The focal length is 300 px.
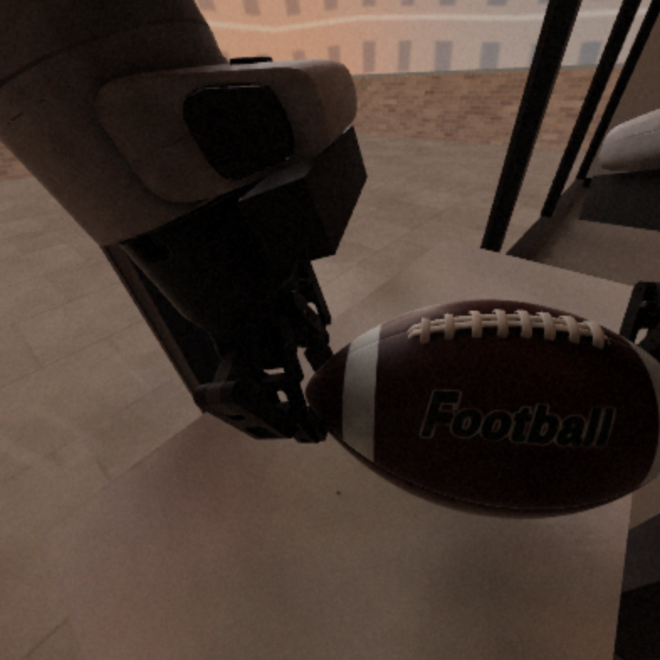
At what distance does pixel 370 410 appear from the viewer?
172mm

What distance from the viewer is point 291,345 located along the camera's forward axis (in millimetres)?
184

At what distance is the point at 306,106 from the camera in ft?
0.298

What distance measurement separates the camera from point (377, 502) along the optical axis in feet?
0.869

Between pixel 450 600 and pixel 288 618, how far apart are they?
12.3 cm

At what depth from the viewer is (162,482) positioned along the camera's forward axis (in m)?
0.301

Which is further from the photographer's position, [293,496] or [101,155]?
[293,496]

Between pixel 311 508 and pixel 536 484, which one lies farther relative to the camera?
pixel 311 508

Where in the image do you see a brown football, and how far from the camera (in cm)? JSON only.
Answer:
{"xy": [565, 393], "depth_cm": 13.5}

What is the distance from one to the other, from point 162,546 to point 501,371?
0.308 metres

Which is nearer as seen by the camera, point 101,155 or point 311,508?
point 101,155

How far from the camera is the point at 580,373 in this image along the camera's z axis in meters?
0.138

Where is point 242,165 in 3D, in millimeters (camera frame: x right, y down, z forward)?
(-28, -53, 104)

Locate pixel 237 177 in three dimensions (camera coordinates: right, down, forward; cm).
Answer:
(-3.0, -5.1, 10.7)

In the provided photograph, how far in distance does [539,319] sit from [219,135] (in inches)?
6.69

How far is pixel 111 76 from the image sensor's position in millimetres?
97

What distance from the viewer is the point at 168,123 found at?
0.100m

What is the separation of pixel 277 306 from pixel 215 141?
0.099 m
